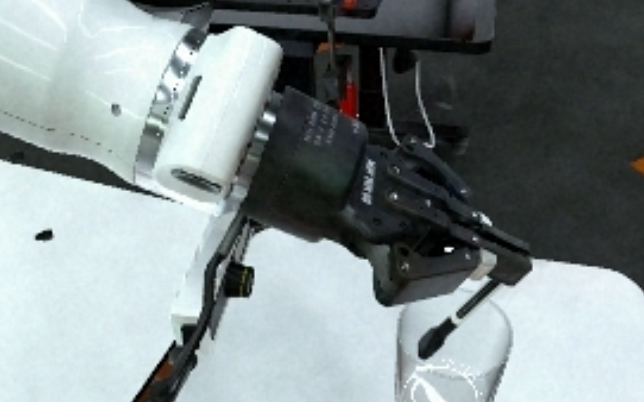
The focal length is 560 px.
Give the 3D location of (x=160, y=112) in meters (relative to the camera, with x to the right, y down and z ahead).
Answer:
(-0.073, -0.039, 0.268)

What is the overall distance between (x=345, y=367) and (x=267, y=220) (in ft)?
0.692

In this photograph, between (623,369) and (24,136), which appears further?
(623,369)

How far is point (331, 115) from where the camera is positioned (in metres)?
0.301

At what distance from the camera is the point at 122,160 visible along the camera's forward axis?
0.921 ft

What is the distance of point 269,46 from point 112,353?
358 mm

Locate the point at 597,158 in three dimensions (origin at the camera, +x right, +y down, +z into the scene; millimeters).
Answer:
(890, -136, 1762)

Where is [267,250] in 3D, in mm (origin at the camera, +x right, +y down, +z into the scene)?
(-55, 53, 581)

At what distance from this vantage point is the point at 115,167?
29.0 centimetres

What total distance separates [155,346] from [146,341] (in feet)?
0.036

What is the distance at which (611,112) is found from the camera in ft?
6.474

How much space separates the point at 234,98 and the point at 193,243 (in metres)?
0.390

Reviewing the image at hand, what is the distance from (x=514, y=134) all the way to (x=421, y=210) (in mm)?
1703

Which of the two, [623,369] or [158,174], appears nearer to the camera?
[158,174]

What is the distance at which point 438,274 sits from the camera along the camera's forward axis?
0.938 ft

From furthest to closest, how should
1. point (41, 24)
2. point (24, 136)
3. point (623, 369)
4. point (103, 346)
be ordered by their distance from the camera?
point (103, 346)
point (623, 369)
point (24, 136)
point (41, 24)

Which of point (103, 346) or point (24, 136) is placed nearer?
point (24, 136)

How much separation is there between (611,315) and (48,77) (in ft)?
1.557

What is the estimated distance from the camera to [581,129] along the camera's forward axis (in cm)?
189.7

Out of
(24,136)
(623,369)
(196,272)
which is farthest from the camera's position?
(623,369)

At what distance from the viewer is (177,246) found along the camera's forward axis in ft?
1.951

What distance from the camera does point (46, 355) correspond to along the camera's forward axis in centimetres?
49.2

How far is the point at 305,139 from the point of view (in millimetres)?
286
